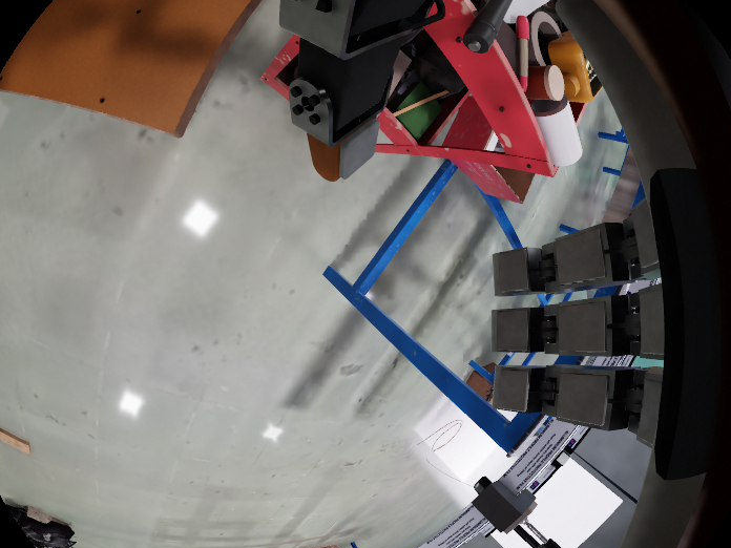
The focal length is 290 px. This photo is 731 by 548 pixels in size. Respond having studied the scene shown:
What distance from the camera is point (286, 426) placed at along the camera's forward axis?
1.220 meters

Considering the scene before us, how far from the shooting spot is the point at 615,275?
4.32 inches

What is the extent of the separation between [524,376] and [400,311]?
1144 millimetres

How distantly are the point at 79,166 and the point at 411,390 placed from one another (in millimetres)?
1805

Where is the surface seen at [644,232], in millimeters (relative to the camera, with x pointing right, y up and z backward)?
(118, 19, -83)

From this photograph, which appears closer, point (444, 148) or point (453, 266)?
point (444, 148)

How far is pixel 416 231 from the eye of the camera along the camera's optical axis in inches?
45.70

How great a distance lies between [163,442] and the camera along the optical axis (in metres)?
0.911

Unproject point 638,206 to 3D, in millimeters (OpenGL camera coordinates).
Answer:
(121, 32, -88)

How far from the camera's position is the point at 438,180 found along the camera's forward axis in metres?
0.845

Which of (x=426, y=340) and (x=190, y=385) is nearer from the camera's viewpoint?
(x=190, y=385)

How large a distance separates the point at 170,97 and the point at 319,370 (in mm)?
1099

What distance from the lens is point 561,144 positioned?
28.0cm

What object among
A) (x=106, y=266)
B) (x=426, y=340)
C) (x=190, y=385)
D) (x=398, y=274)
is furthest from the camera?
(x=426, y=340)

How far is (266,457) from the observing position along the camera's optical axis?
1237 millimetres

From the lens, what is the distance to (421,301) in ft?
4.381

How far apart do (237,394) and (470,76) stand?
1208mm
